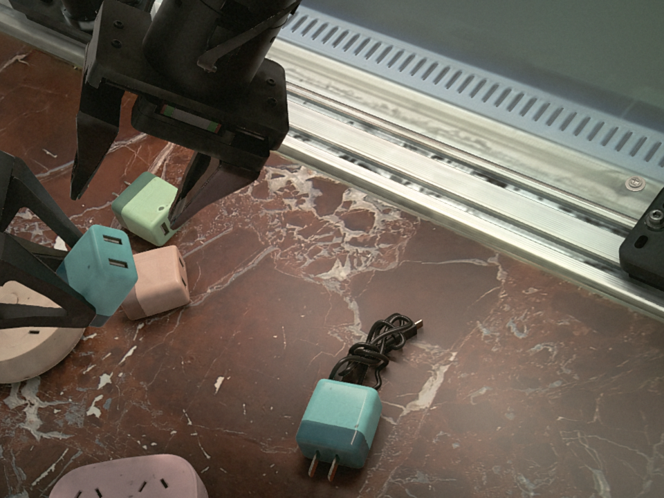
[request] From where this photo was taken, how far away is the bundled black cable at 348,364?
[reply] 77.5 cm
[request] closer to camera: the blue plug at 86,265 or point 419,344?
[reply] the blue plug at 86,265
[request] depth of point 657,386
[reply] 74.2 cm
[request] Check whether the distance from the camera to point 159,436 is below 100 cm. Reply YES or NO.
[reply] YES
